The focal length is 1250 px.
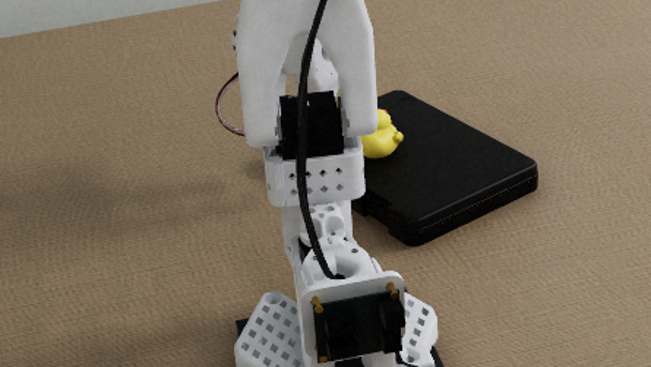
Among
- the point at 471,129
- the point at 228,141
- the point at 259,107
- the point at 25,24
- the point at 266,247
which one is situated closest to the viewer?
the point at 259,107

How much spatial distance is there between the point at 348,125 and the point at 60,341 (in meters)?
0.21

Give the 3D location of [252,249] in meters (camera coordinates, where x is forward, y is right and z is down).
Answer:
(0.790, -0.046, 0.041)

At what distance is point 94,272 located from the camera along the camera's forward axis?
781 millimetres

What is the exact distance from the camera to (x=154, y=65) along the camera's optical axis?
40.87 inches

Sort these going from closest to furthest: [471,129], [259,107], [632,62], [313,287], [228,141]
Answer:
[313,287]
[259,107]
[471,129]
[228,141]
[632,62]

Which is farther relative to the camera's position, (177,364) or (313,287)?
(177,364)

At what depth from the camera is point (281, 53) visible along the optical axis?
24.82 inches

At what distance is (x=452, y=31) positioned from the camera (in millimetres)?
1050

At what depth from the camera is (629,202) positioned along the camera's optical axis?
2.631 feet

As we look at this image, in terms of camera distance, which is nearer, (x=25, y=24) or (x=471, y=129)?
(x=471, y=129)

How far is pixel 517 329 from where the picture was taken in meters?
0.70

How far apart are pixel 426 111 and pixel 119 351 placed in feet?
0.97

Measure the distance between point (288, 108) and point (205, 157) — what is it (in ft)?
0.84

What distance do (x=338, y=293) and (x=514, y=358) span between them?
13.2 centimetres

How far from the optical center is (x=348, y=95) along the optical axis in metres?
0.65

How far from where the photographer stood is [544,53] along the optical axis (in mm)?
1000

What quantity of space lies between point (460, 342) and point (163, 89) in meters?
0.40

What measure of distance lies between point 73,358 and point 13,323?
56mm

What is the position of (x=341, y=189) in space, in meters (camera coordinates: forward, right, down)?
(0.669, 0.009, 0.003)

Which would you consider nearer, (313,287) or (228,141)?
(313,287)

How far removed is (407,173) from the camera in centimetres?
81.5

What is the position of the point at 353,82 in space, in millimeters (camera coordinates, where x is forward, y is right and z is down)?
(641, 14, -52)
